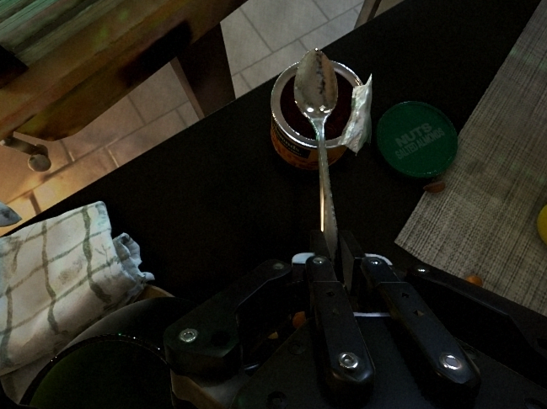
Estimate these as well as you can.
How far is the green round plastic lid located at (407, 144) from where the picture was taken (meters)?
0.284 m
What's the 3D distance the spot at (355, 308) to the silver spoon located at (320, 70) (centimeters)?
21.5 cm
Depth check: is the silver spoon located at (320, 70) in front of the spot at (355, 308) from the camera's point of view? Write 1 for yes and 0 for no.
1
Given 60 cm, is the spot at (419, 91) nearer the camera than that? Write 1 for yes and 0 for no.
1
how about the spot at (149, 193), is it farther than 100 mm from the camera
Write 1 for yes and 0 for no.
1
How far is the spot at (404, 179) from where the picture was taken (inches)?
11.2 in
